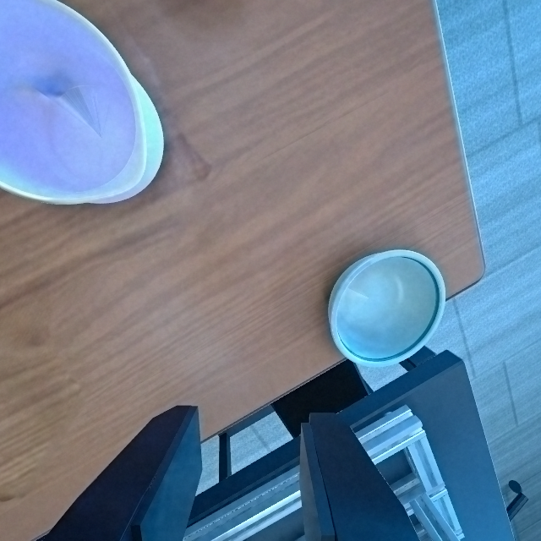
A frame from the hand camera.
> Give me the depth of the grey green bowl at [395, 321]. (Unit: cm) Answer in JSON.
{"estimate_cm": 16.9}
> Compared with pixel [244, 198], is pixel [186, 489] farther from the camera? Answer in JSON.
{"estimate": false}
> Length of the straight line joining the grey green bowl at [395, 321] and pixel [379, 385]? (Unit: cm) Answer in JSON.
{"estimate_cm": 114.2}
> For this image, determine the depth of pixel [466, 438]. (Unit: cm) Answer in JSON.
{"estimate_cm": 27.7}
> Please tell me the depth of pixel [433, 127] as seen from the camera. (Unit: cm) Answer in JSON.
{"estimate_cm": 14.5}
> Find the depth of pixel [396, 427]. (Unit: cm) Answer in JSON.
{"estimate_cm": 22.7}
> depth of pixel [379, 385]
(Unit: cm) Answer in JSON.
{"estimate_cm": 112.8}
